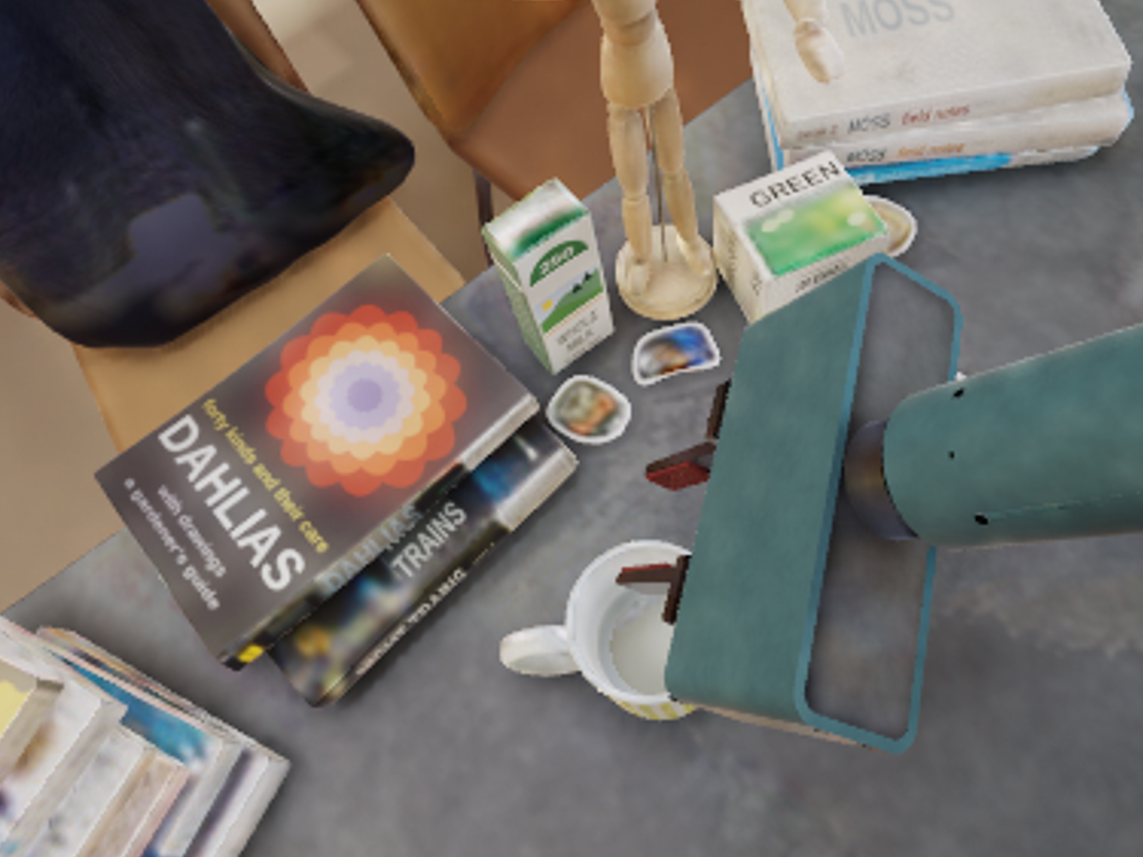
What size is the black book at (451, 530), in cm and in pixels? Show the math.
True size ≈ 20.8 cm
Edges: (292, 683), (553, 433)
Size in the image = √((553 - 292)² + (683 - 433)²) = 361 px
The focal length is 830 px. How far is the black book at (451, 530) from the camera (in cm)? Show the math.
Distance = focal length × true size / size in the image = 830 × 20.8 / 361 = 47.8 cm
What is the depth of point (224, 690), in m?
0.504
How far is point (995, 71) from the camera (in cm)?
55.2
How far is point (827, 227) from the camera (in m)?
0.512
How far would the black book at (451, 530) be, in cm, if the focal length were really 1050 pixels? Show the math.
Distance = focal length × true size / size in the image = 1050 × 20.8 / 361 = 60.5 cm
